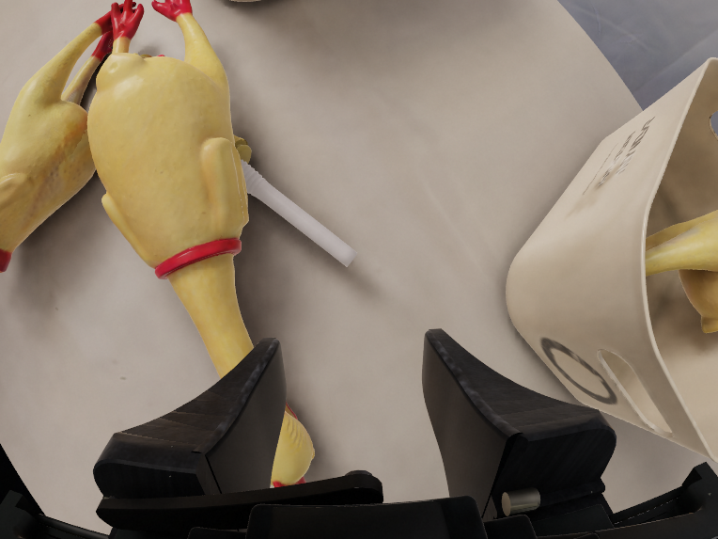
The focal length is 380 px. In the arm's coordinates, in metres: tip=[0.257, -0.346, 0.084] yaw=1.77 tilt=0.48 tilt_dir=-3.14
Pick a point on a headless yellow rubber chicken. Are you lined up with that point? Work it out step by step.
Headless yellow rubber chicken: at (39, 181)
Spot straight below the gripper: (333, 335)
Offset right in the image ~ -0.192 m
Offset up in the image ~ 0.103 m
Image right, in the arm's axes = (cos(yaw), sin(yaw)) = (cos(1.77), sin(1.77)) = (-0.198, 0.980)
Image up, in the arm's axes = (-sin(yaw), cos(yaw)) = (-0.980, -0.198)
Move = offset right * image right + offset up * image up = -0.192 * (-0.198, 0.980) + 0.103 * (-0.980, -0.198) = (-0.063, -0.209) m
New position = tip + move = (0.257, -0.346) + (-0.063, -0.209) = (0.194, -0.555) m
Length of the move = sqrt((-0.063)**2 + (-0.209)**2) = 0.218 m
Lined up (within 0.02 m)? 0.218 >= 0.02, so no
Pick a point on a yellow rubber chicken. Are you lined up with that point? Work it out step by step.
Yellow rubber chicken: at (176, 201)
Spot straight below the gripper: (333, 335)
Offset right in the image ~ -0.078 m
Offset up in the image ~ 0.070 m
Image right, in the arm's axes = (cos(yaw), sin(yaw)) = (cos(1.77), sin(1.77)) = (-0.198, 0.980)
Image up, in the arm's axes = (-sin(yaw), cos(yaw)) = (-0.980, -0.198)
Move = offset right * image right + offset up * image up = -0.078 * (-0.198, 0.980) + 0.070 * (-0.980, -0.198) = (-0.053, -0.090) m
New position = tip + move = (0.257, -0.346) + (-0.053, -0.090) = (0.204, -0.436) m
Length of the move = sqrt((-0.053)**2 + (-0.090)**2) = 0.104 m
Lined up (within 0.02 m)? 0.104 >= 0.02, so no
